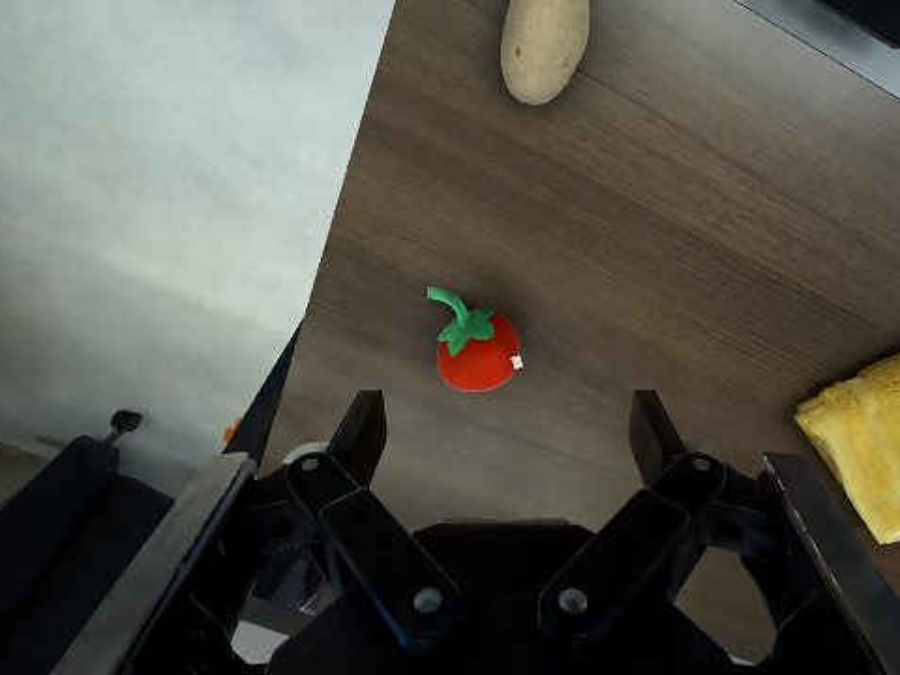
Is the beige potato located at (563, 32) leftward or rightward of the gripper?
Right
Is the fingertip distance to the red tomato located at (495, 353) shorter than 6 inches? Answer yes or no.
Yes
How far sideways must you move the gripper to be aligned with the surface at (415, 2)?
1.9 inches to the left
Q: lateral offset of the surface at (810, 102) from the end effector's fingertips.
6.4 inches to the right
What is the current distance between the fingertips and the surface at (531, 295)?
About 5.7 inches
How far in the gripper's pointing direction does the beige potato located at (563, 32) lie beyond the fingertips?
About 3.9 inches
distance from camera to the surface at (415, 2)?
About 9.9 inches
